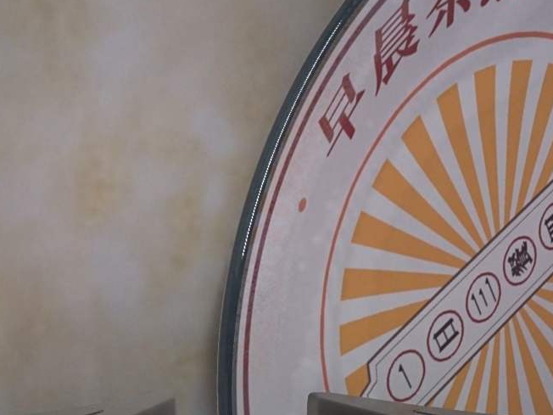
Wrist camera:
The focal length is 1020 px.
**Along the line the hand is pointing, how far ahead of the fingertips does point 141,48 lie? Use a full sentence.**
Ignoring sideways offset, point 141,48 is ahead of the fingertips along the tool axis by 0.040 meters.

**What move in the plane at right angles to the fingers makes the tool tip face point 141,48 head-on? Use a full sentence.**
Aiming the tool tip at point 141,48 without moving forward requires 0.018 meters to the left and 0.058 meters up.

